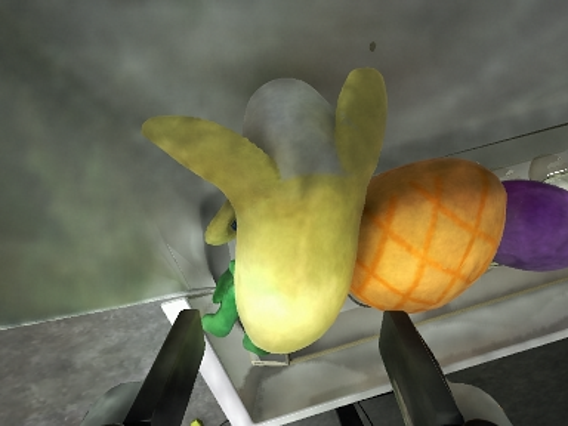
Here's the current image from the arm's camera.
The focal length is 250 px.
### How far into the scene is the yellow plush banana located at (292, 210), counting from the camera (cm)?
8.9

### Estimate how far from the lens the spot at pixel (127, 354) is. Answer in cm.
133.9

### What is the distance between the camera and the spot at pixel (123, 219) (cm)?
12.6

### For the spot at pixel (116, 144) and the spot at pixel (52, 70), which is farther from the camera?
spot at pixel (116, 144)

